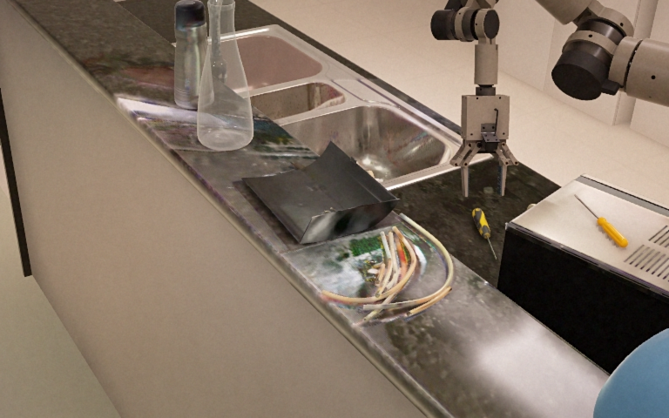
1. Tell me how far into the scene the yellow black screwdriver near 482,225 sits, measured from the camera. Report lengths in centimeters. Number only.
172
2. Tell me how far into the scene the long tube near 422,300 sits, measured from the camera. Report lengths in centimeters. Number only.
121
3. Tell me how far into the scene the point at 593,314 sits, measured from the camera. Report lengths in centimeters. Number only.
123
4. Tell me how far into the scene the glass carafe near 214,117 sits, measured from the camera. Report lengths in centimeters. Number only.
153
5. Tell me how far into the scene the black bent panel near 334,169 sits, measured from the camera. Report lengths in centimeters. Number only.
148
6. Tell me how far into the scene the point at 194,85 sits, measured from the camera. Report lengths in centimeters. Number only.
168
7. What's the depth of the point at 82,127 in this frame, in centimeters? Number only.
208
